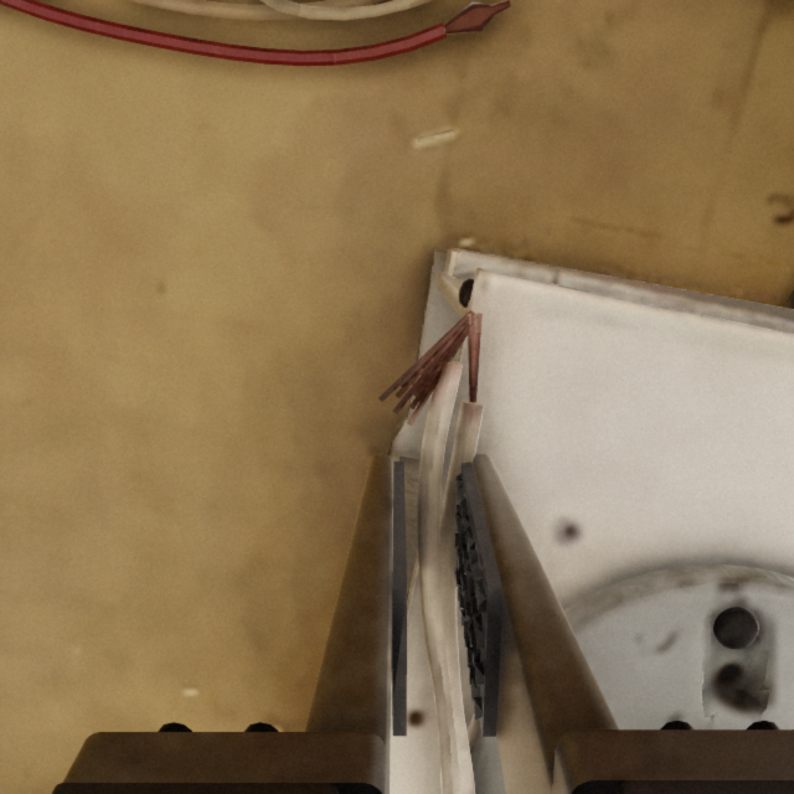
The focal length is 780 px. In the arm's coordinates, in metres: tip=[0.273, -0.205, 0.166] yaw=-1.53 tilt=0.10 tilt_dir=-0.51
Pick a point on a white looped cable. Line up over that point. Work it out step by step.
White looped cable: pixel (315, 13)
Where the gripper would land: (398, 392)
Offset right in the picture ≈ -0.026 m
Offset up in the picture ≈ 0.122 m
Picture right, in the arm's axes = (cos(yaw), sin(yaw)) = (cos(-1.53), sin(-1.53)) = (0.041, -0.999)
Picture up, in the arm's axes = (-sin(yaw), cos(yaw)) = (0.999, 0.041)
Move = offset right * picture right + offset up * picture up = -0.026 * (0.041, -0.999) + 0.122 * (0.999, 0.041) = (0.121, 0.031) m
Target = tip + move = (0.273, -0.205) + (0.121, 0.031) = (0.394, -0.174) m
Distance to move = sqrt(0.121^2 + 0.031^2) = 0.125 m
Lined up before moving (within 0.02 m)? 0.125 >= 0.02, so no
